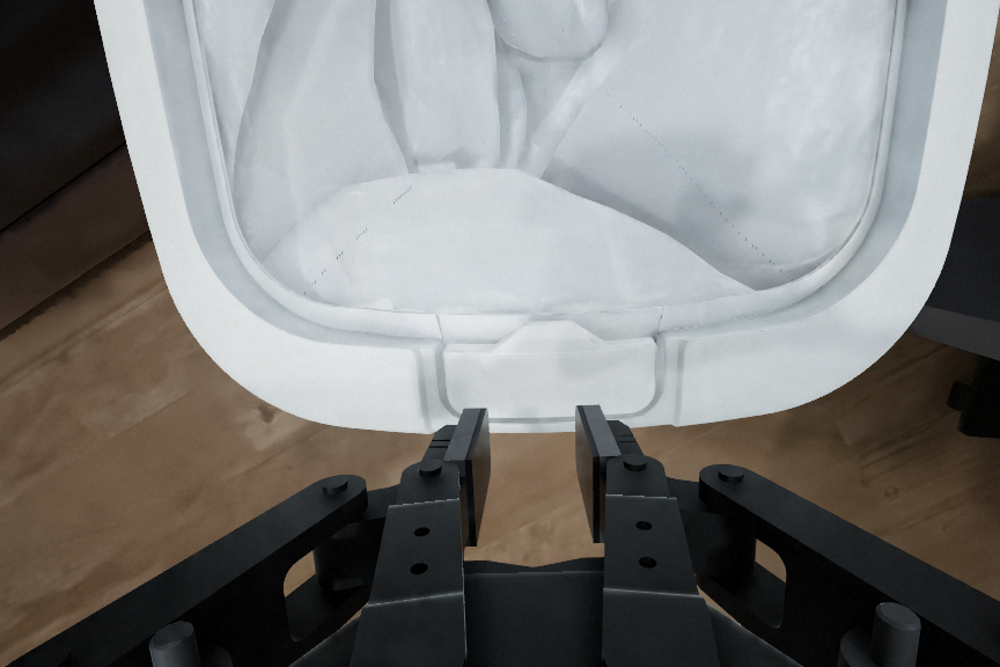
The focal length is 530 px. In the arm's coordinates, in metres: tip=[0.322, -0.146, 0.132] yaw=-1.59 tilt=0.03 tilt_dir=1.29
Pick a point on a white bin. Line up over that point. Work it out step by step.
White bin: at (880, 262)
Where the gripper would land: (535, 386)
Offset right in the image ≈ 0.128 m
Offset up in the image ≈ 0.043 m
Image right, in the arm's axes = (cos(yaw), sin(yaw)) = (cos(-1.59), sin(-1.59)) = (-0.019, -1.000)
Image up, in the arm's axes = (-sin(yaw), cos(yaw)) = (1.000, -0.019)
Move = offset right * image right + offset up * image up = 0.128 * (-0.019, -1.000) + 0.043 * (1.000, -0.019) = (0.041, -0.129) m
New position = tip + move = (0.322, -0.146) + (0.041, -0.129) = (0.363, -0.275) m
Distance to move = sqrt(0.041^2 + (-0.129)^2) = 0.135 m
Lined up to begin with (within 0.02 m)? 0.135 >= 0.02, so no
